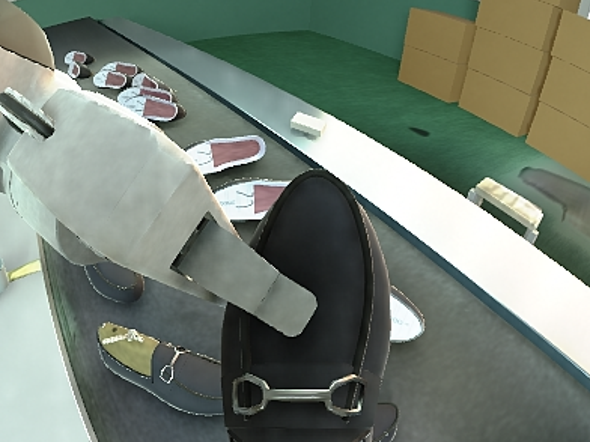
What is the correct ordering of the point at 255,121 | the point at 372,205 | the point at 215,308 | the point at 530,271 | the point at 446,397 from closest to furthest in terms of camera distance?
the point at 446,397 → the point at 215,308 → the point at 530,271 → the point at 372,205 → the point at 255,121

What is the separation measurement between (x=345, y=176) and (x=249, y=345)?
0.781 meters

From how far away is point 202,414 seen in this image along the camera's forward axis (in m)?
0.448

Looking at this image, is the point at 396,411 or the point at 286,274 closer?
the point at 286,274

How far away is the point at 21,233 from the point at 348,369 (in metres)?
0.800

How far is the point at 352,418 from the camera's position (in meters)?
0.136

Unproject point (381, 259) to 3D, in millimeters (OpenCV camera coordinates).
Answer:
(43, 19, 190)

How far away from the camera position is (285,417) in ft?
0.420

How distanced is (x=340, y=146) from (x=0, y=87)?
3.086ft

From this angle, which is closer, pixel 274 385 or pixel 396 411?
pixel 274 385

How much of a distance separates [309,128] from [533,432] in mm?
906

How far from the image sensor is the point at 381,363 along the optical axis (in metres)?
0.169

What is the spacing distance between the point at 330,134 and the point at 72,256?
3.189 feet

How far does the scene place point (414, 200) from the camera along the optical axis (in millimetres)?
846

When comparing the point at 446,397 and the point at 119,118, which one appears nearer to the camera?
the point at 119,118

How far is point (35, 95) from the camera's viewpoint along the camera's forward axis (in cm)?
16.8

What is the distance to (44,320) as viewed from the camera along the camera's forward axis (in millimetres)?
515

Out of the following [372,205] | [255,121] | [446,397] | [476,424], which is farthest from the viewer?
[255,121]

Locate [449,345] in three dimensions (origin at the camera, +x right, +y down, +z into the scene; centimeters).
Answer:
(24.8, 19.9, 56.6)

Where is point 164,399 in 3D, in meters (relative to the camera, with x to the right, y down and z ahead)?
(-0.174, 0.228, 0.449)

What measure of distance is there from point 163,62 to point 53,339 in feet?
5.329

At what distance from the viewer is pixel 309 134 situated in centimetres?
108.3

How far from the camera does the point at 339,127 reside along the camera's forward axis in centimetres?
113.9
